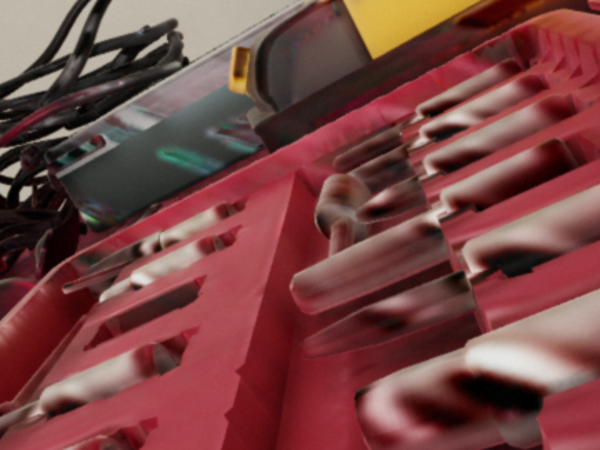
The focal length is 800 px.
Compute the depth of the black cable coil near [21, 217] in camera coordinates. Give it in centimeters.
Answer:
33 centimetres
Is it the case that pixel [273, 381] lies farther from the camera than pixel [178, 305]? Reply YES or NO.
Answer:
NO
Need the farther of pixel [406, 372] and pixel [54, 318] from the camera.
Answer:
pixel [54, 318]
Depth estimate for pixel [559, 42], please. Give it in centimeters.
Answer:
14 centimetres
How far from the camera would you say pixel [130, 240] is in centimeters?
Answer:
18 centimetres
